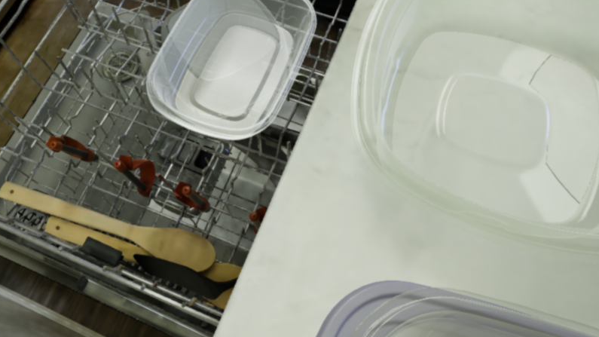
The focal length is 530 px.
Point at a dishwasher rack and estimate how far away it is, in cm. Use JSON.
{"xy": [91, 252], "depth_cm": 53.3}
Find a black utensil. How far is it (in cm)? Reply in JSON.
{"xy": [195, 282], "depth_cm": 60.6}
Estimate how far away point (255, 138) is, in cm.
76.7
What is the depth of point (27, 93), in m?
1.378
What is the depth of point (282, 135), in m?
0.704
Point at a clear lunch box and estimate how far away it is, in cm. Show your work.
Position in the image: (246, 72)
Edge pixels: (174, 25), (292, 84)
Span in pixels = sqrt((292 - 174)^2 + (84 - 25)^2) = 132 px
Physical span: about 15.9 cm
Depth = focal length * physical span / span in pixels = 530 * 15.9 / 132 = 63.8 cm
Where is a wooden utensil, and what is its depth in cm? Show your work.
Position in the image: (168, 244)
Edge pixels: (3, 184), (216, 259)
Span in pixels = sqrt((216 - 3)^2 + (259 - 184)^2) = 226 px
Physical span: about 30.4 cm
Depth = focal length * physical span / span in pixels = 530 * 30.4 / 226 = 71.3 cm
